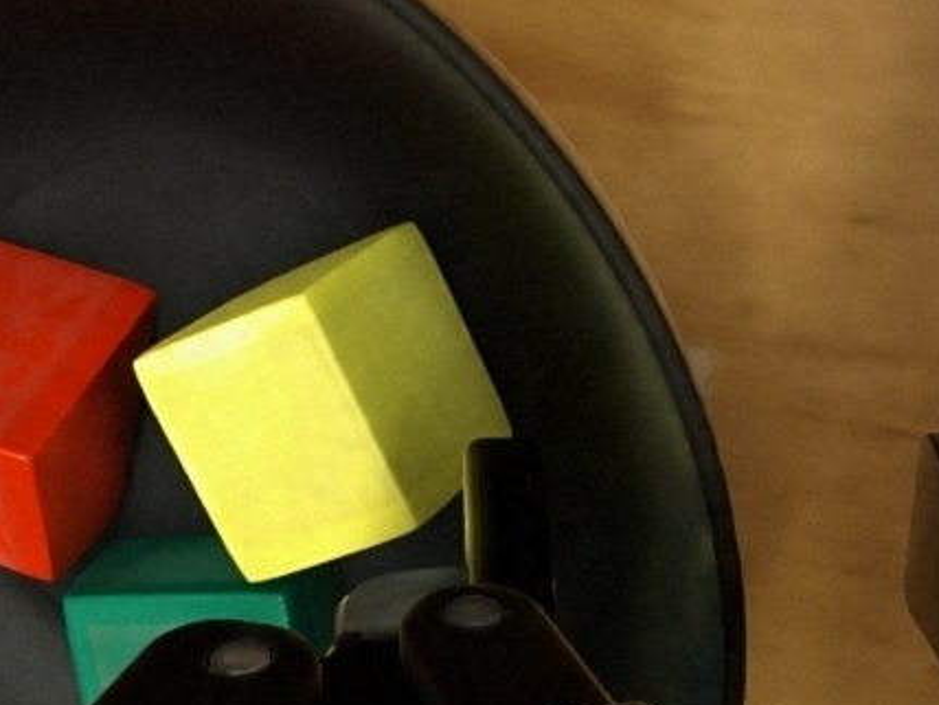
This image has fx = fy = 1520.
<question>Ignore everything else; how wide is the yellow block at pixel (338, 427)?
[A] 9.7 centimetres [B] 2.8 centimetres [C] 4.2 centimetres [D] 6.4 centimetres</question>
<answer>C</answer>
<question>Please report the distance between the lens and the yellow block at pixel (338, 427).
[A] 19.0 centimetres [B] 32.4 centimetres</question>
<answer>A</answer>
